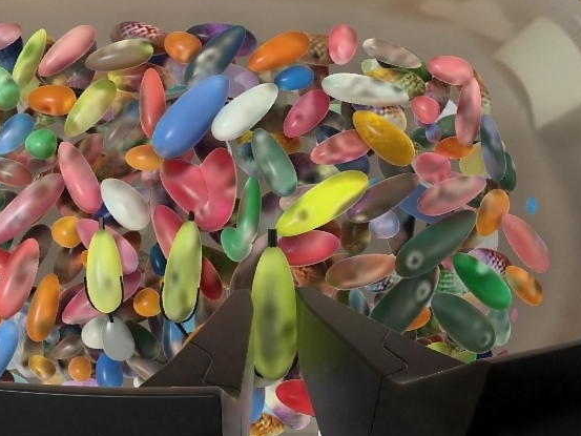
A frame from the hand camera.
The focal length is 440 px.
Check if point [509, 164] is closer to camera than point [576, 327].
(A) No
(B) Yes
(A) No

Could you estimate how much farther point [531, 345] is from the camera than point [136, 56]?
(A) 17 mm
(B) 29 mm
(B) 29 mm

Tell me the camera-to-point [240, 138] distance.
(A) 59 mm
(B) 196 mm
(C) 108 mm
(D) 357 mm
(B) 196 mm

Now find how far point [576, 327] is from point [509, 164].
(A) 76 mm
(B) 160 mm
(A) 76 mm

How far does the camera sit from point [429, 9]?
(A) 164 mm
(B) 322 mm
(A) 164 mm

